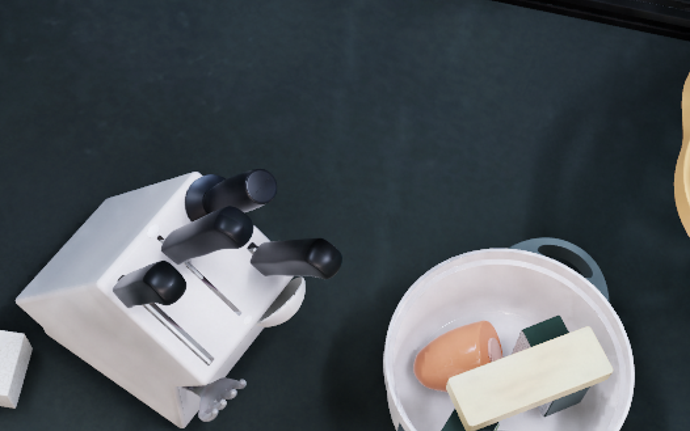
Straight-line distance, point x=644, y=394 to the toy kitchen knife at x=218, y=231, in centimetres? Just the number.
27.0
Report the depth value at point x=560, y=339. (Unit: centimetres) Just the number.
56.2
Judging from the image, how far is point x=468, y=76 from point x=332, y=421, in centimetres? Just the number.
22.4
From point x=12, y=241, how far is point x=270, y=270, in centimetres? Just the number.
19.9
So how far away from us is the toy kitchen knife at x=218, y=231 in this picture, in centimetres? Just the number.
44.7
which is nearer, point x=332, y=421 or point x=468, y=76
point x=332, y=421
